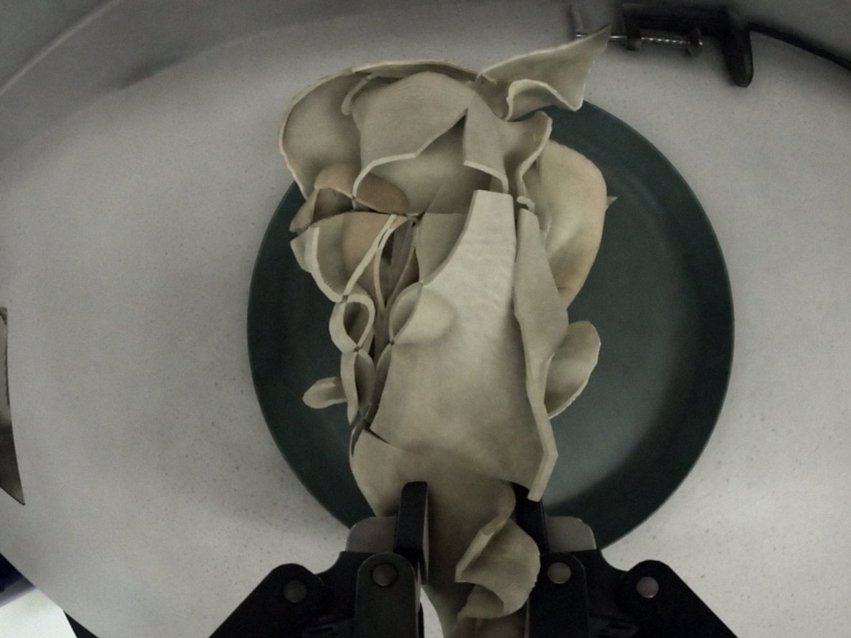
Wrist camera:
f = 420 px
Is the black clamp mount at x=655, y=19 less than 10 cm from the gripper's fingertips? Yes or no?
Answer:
no
